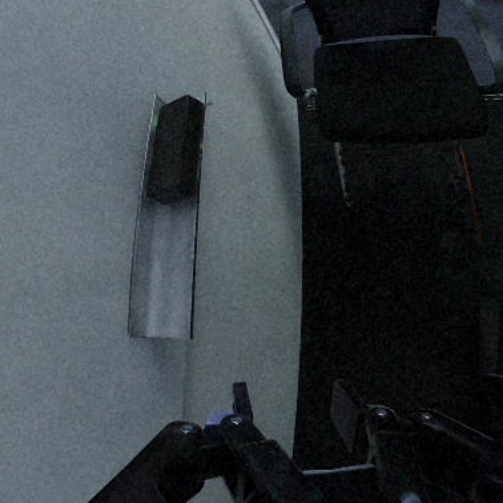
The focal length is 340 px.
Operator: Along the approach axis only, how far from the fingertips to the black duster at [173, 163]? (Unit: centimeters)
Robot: ~18.5 cm
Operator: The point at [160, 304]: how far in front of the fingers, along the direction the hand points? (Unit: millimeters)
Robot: ~192 mm
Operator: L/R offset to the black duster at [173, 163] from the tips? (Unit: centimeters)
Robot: 8.7 cm to the left
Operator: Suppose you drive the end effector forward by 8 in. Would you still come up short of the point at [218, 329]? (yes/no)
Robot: Yes
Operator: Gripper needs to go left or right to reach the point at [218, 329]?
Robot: Left
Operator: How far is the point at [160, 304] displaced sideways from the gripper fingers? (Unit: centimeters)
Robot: 10.3 cm to the left
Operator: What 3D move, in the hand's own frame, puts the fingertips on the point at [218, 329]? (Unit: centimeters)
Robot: 4.4 cm to the left; 5.8 cm down; 38.4 cm forward
